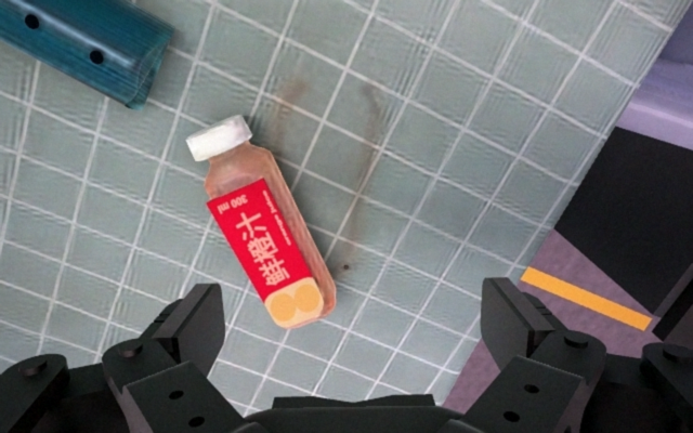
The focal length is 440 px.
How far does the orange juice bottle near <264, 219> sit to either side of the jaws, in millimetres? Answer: Left: 57 millimetres
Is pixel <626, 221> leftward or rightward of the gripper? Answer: Right
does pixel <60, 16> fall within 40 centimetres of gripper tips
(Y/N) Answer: Y
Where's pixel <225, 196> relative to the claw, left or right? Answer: Left
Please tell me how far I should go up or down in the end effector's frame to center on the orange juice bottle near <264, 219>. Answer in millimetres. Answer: Down: 10 millimetres
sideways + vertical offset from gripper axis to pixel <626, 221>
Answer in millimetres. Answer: Right: 284 millimetres / down: 53 millimetres
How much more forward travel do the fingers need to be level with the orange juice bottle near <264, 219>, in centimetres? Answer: Approx. 14.6 centimetres
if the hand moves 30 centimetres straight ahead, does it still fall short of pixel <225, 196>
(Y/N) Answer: N
